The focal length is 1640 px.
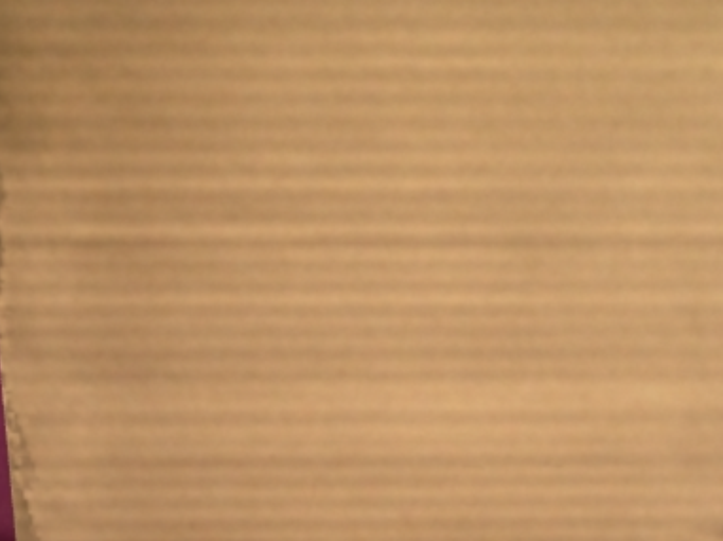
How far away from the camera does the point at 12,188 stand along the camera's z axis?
0.135 m

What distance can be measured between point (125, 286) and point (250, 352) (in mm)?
12

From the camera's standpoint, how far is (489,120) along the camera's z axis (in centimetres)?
13.2

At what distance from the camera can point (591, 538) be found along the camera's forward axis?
146mm

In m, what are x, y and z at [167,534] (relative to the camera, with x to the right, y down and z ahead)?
(-0.017, 0.023, 0.146)

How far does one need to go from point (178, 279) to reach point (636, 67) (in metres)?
0.041

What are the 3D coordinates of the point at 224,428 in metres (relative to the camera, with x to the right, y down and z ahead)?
(-0.012, 0.014, 0.142)

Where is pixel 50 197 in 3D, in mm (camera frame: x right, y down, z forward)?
(-25, -6, 135)

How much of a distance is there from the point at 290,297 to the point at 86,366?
0.018 metres

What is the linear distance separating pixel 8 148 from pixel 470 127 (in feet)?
0.122

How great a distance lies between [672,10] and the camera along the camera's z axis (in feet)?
0.424

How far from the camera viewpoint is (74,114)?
13.2cm

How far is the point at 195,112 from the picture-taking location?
13.2cm

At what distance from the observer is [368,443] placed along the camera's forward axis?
14.3 centimetres

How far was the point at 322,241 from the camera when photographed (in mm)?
136

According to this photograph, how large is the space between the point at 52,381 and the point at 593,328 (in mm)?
46

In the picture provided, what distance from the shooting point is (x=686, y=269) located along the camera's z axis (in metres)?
0.137
